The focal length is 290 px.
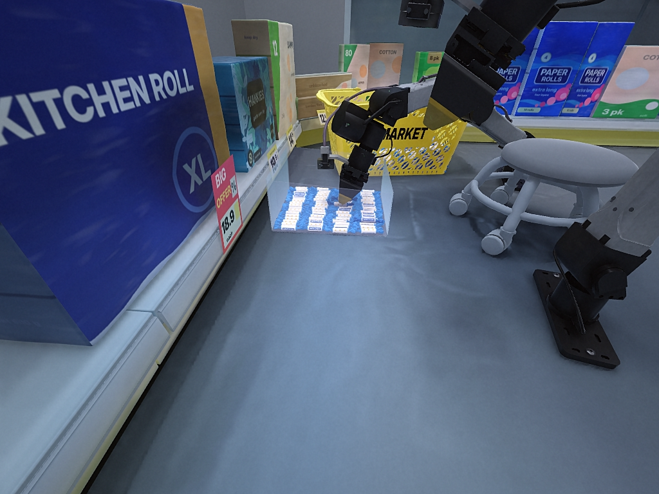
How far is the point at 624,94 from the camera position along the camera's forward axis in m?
1.173

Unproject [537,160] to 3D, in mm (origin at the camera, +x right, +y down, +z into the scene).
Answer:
(398, -166, 559)

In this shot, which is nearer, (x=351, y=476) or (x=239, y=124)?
(x=351, y=476)

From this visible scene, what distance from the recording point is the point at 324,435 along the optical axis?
0.339 meters

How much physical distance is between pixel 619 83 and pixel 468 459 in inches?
61.60

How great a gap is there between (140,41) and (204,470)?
0.483 meters

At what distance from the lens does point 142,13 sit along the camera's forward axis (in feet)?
1.106

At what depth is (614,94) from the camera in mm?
1176

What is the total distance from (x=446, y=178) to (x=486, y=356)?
2.280 ft

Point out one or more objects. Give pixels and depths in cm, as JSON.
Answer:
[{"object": "yellow plastic basket", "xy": [421, 137], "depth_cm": 91.4}]

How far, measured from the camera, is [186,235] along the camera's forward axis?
1.497 ft

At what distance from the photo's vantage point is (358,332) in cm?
45.9

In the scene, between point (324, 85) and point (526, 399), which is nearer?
point (526, 399)

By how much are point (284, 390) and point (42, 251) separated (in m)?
0.293

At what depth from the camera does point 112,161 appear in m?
0.304

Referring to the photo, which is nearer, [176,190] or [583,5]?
[583,5]

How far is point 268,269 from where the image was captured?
58.4cm

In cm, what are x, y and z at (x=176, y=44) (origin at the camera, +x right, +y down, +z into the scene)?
(-21.0, -27.8, 40.2)
